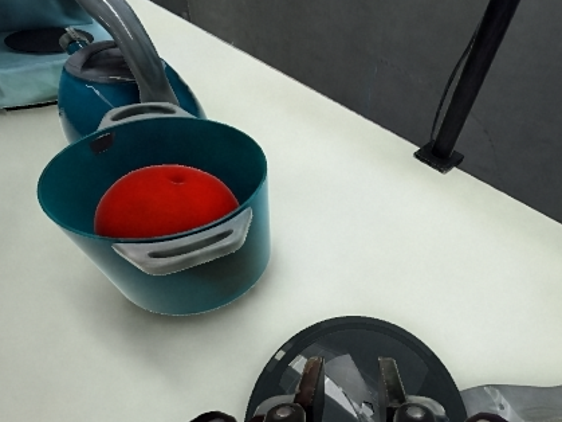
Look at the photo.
Camera distance of the blue pot @ <201, 256>?
Options: 10.2 inches | 5.9 inches
5.9 inches
Along the camera's depth axis, how much farther is point <550, 10> than point <154, 160>?
Options: 17.2 inches | 9.8 inches | 5.6 inches | 30.3 inches
9.8 inches
Range to point <549, 187>?
Options: 39.7 inches | 24.6 inches
24.6 inches
How much is the distance from point <255, 208> to the blue pot @ <201, 256>?
Options: 6.0 inches | 10.9 inches | 3.4 inches | 1.9 inches
1.9 inches
Next: point <110, 276> or point <111, 63>, which is closer to the camera?
Options: point <111, 63> | point <110, 276>
point <110, 276>
Work out how far point <154, 160> is from point <110, 276>.
Options: 3.7 inches | 12.7 inches | 6.9 inches
3.7 inches
